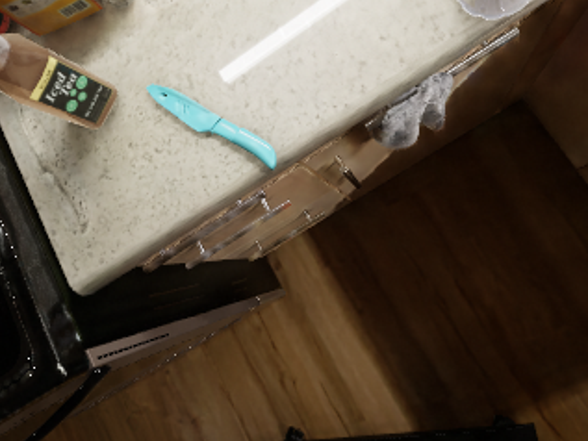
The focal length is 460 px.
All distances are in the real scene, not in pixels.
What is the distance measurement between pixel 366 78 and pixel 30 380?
49.7cm

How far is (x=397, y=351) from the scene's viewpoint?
4.223 feet

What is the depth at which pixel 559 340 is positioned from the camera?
3.908 feet

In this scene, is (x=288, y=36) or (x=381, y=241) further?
(x=381, y=241)

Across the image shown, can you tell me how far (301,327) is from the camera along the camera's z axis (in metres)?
1.358

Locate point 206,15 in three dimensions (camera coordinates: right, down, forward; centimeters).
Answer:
(-10.7, -25.2, 54.5)

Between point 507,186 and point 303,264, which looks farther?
point 303,264

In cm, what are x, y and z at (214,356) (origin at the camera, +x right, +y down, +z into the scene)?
(-24.7, 41.4, 142.1)

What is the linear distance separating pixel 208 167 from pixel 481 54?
35.1cm

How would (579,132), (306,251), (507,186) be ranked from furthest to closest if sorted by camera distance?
(306,251) → (507,186) → (579,132)

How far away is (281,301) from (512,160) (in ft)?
2.489

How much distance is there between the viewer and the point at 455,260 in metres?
1.261

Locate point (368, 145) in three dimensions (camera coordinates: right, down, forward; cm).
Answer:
(12.7, -13.2, 78.6)

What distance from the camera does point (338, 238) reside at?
4.405ft

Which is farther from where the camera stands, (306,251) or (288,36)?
(306,251)

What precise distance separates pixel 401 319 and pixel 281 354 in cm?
36.7

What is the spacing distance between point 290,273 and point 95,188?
86.0 centimetres

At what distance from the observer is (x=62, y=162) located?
0.586 metres

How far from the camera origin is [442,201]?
50.24 inches

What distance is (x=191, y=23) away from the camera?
54.9 centimetres

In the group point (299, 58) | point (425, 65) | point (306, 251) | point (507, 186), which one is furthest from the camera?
point (306, 251)

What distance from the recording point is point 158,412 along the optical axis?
4.782ft

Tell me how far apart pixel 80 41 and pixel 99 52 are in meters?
0.035
